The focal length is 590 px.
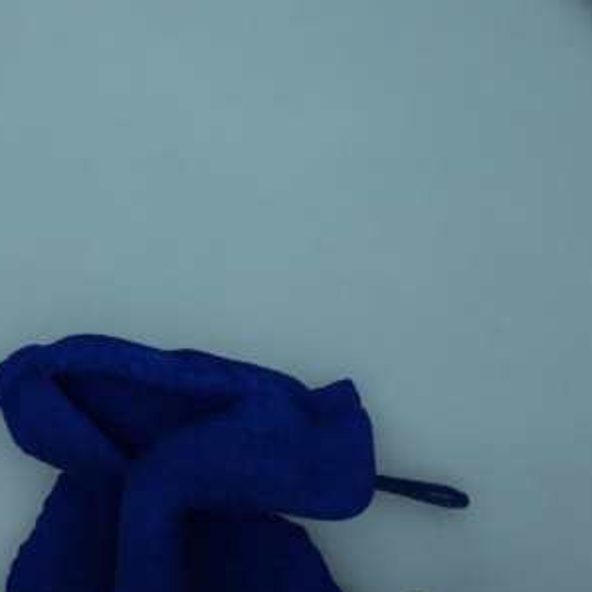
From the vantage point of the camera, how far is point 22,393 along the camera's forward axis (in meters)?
0.169

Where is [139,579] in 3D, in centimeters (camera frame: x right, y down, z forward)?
(-4.0, 6.9, 14.3)

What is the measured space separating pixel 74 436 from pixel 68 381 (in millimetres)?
20

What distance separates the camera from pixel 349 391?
19.0cm

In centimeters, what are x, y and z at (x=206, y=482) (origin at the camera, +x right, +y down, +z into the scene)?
(-2.5, 4.8, 15.5)

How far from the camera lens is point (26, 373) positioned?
169mm

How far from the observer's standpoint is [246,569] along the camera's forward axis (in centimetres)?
17.7

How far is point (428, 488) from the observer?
0.661 feet

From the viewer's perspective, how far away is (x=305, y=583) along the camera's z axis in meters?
0.183

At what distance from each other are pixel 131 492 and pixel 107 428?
33mm

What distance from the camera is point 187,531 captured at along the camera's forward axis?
16.5 centimetres

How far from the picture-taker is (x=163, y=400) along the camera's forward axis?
0.569 ft

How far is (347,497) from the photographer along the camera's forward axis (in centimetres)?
16.5

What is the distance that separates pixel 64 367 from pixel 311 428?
0.237 ft

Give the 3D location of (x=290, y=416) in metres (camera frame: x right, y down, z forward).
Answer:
(-0.004, 0.032, 0.163)
